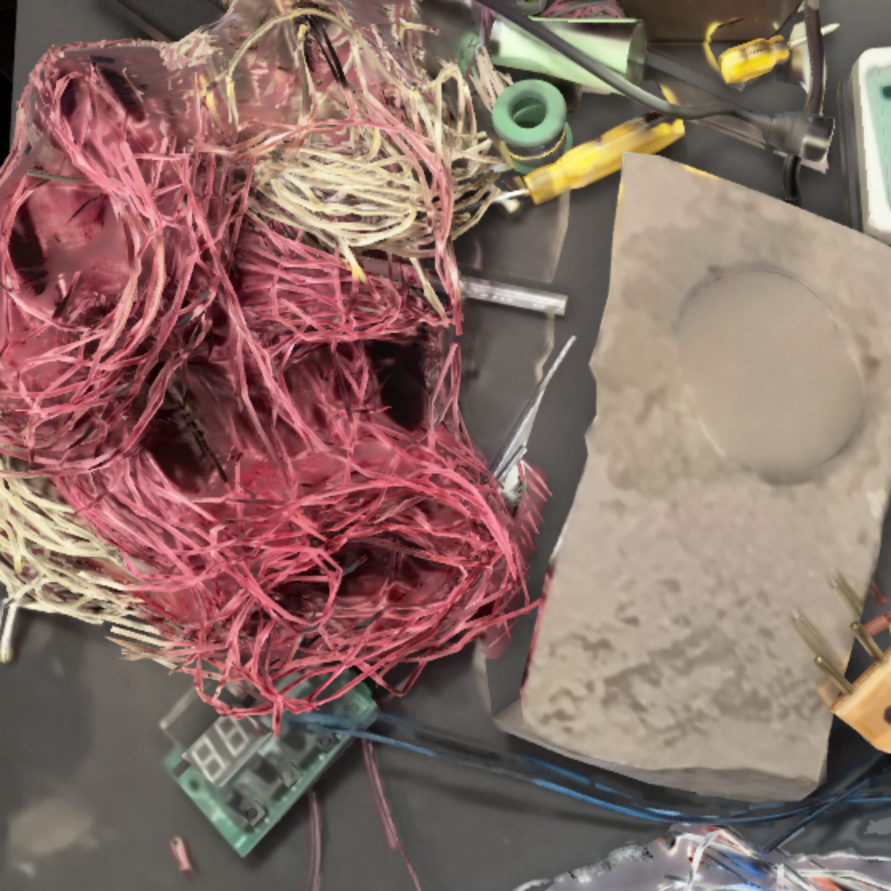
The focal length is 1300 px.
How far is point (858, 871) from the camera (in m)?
0.49
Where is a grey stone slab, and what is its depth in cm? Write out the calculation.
Location: (712, 411)
Edge pixels: (654, 783), (786, 203)
Size in the image = sqrt((786 - 654)^2 + (783 - 203)^2) = 595 px
Actual size: about 23.7 cm
Depth = focal length * actual size / size in the image = 1300 * 23.7 / 595 = 51.8 cm
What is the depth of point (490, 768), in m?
0.52
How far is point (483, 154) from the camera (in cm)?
54.9
